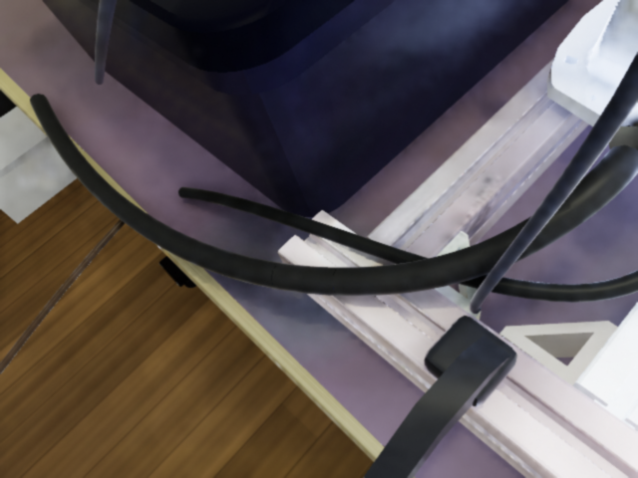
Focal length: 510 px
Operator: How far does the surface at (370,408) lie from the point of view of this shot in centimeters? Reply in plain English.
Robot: About 27.3 centimeters from the camera.
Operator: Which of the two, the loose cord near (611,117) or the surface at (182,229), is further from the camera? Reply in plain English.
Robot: The farther one is the surface at (182,229).
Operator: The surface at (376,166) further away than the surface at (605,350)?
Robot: yes
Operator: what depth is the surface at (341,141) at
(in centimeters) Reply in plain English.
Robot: The depth is 29.3 centimeters.
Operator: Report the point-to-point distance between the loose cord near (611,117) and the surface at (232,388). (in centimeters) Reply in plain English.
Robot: Close to 126.4 centimeters.
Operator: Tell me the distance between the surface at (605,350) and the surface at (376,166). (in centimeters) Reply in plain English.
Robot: I get 17.7 centimeters.
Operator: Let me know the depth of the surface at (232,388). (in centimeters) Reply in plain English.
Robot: 128.1 centimeters from the camera.
